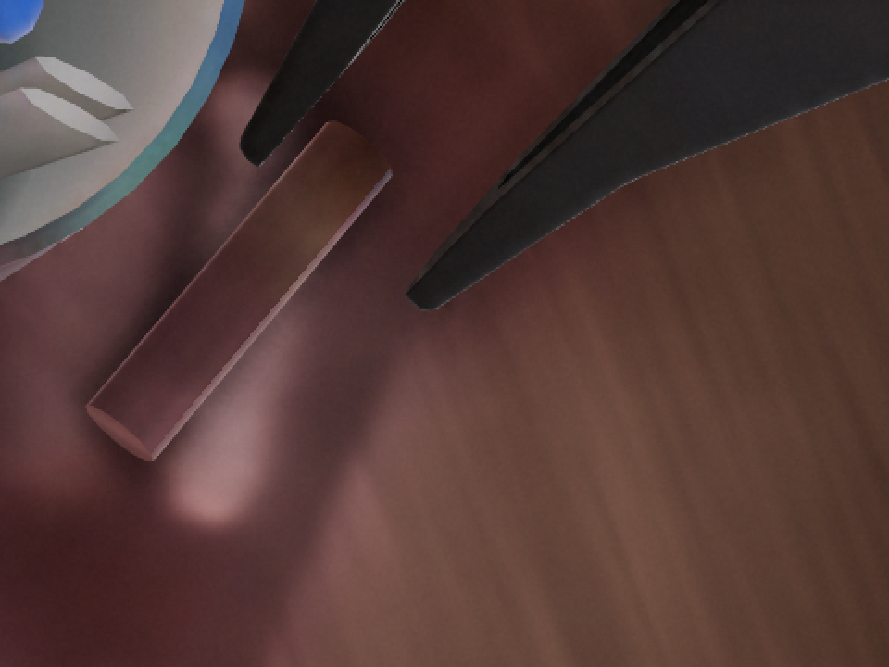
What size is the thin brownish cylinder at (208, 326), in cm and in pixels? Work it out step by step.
True span: about 4.6 cm
Opposite edges: (114, 439), (366, 139)
Apparent span = sqrt((366 - 114)^2 + (439 - 139)^2) = 392 px
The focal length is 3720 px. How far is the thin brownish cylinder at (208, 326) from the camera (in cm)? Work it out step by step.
Depth = focal length * true span / apparent span = 3720 * 4.6 / 392 = 43.7 cm
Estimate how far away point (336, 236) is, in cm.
43.6
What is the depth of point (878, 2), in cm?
37.3
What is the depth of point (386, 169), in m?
0.44
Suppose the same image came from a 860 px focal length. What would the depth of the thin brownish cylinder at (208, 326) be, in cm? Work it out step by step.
Depth = focal length * true span / apparent span = 860 * 4.6 / 392 = 10.1 cm
